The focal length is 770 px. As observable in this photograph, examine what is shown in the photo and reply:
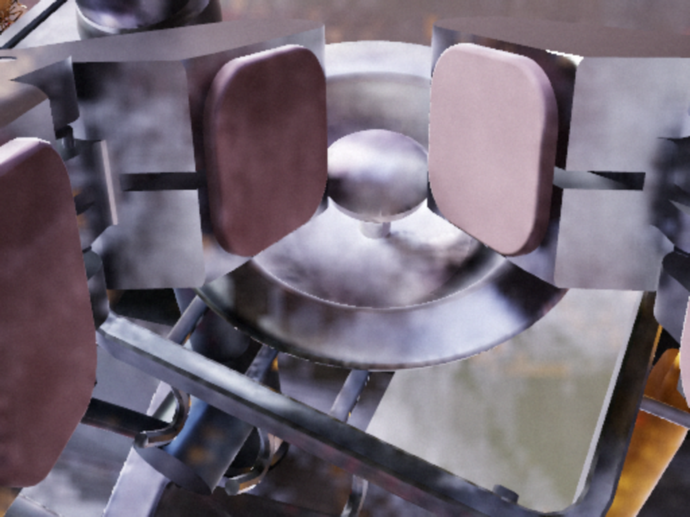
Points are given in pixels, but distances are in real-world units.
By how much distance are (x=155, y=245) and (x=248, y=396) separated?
0.146 ft

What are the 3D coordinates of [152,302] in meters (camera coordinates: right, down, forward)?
(-0.117, 0.027, 0.468)

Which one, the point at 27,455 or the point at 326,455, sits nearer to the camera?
the point at 27,455

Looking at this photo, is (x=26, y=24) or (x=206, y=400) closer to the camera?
(x=206, y=400)

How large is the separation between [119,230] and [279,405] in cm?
5.0

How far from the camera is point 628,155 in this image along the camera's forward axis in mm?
102

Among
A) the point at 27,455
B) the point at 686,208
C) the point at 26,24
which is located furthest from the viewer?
the point at 26,24

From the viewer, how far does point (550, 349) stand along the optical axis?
0.595 ft

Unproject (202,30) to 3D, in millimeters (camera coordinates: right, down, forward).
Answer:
(-24, -38, 127)

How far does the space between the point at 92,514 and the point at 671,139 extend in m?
0.578

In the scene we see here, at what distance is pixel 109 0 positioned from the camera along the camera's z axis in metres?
0.183

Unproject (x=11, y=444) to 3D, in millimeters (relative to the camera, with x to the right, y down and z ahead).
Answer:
(-28, 16, 64)

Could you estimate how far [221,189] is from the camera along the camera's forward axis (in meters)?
0.108

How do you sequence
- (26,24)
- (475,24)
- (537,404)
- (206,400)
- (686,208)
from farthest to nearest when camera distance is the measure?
1. (26,24)
2. (537,404)
3. (206,400)
4. (475,24)
5. (686,208)

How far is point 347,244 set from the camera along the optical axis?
0.163m

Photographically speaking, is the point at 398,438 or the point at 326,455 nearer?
the point at 326,455

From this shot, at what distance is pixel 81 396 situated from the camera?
0.261 ft

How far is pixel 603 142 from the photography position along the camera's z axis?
0.335 ft

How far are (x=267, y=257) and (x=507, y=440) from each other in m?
0.066

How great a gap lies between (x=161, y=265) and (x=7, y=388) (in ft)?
0.160

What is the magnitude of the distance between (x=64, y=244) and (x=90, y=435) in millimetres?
529

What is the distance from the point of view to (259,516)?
0.417 metres

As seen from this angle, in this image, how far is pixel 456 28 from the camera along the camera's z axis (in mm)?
125
